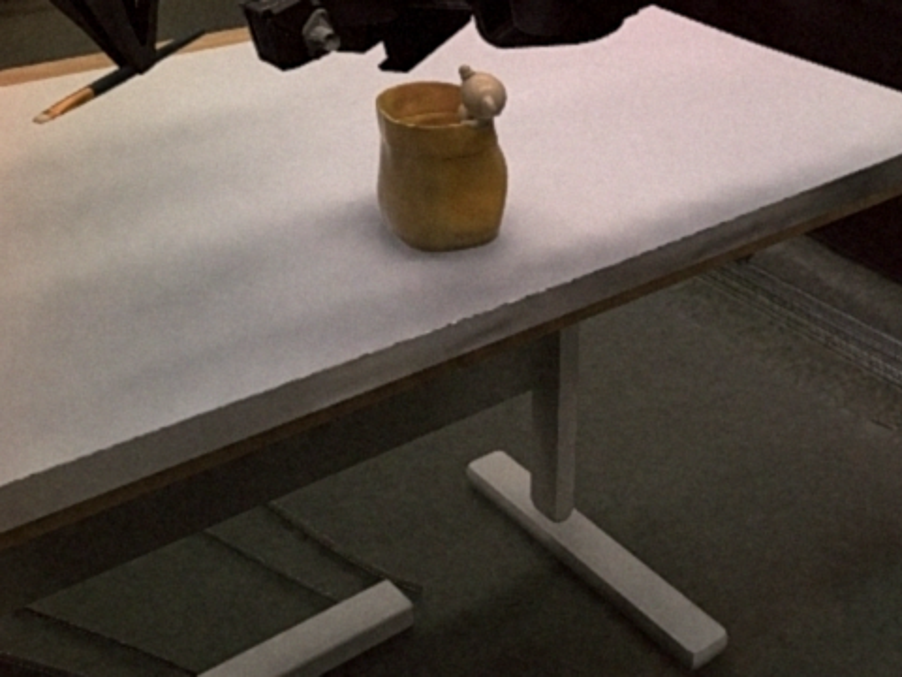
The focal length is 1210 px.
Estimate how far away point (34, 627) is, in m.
1.368
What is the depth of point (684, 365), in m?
1.899
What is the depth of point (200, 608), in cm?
140.4
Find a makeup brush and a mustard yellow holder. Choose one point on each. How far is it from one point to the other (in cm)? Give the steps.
Makeup brush: pixel (68, 104), depth ≈ 62.9 cm
Mustard yellow holder: pixel (436, 157), depth ≈ 68.1 cm
Difference in the image plane ≈ 18.6 cm
Depth difference = 68.1 - 62.9 = 5.2 cm
Distance = √(difference in the image plane² + depth difference²) = √(18.6² + 5.2²) = 19.3 cm
